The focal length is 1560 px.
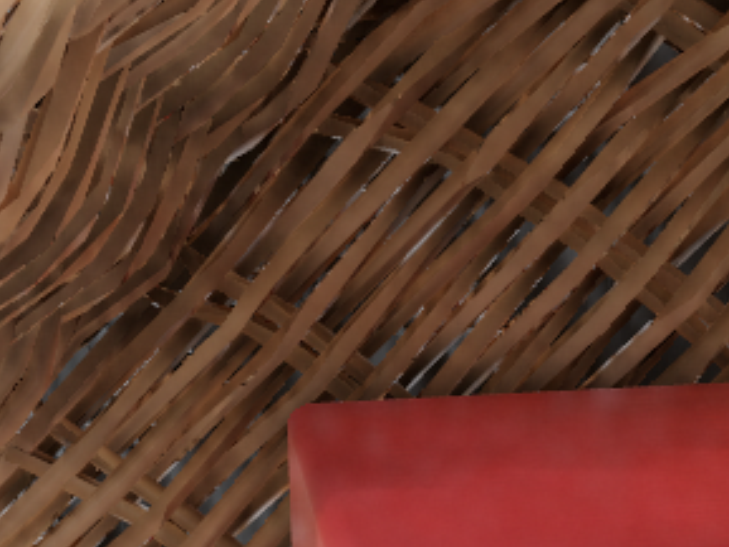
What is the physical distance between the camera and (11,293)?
14.3cm

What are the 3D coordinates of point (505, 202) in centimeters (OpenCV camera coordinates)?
(1.5, -0.7, 16.7)

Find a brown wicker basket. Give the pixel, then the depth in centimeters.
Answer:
(87, 44), 12.8 centimeters

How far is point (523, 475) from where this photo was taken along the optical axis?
0.140 metres

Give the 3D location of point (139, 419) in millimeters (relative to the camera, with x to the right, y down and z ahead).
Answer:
(-25, 16, 170)

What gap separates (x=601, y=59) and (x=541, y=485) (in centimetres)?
5.2

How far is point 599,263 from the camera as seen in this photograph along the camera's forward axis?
0.172 meters

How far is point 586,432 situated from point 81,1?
0.065m

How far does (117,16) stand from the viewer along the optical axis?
131mm

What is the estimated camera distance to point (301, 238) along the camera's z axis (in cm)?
16.8

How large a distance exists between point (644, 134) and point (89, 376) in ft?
0.213

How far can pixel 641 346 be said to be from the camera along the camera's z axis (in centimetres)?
17.1

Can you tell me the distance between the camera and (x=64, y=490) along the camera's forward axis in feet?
0.559

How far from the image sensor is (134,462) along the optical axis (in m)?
0.168
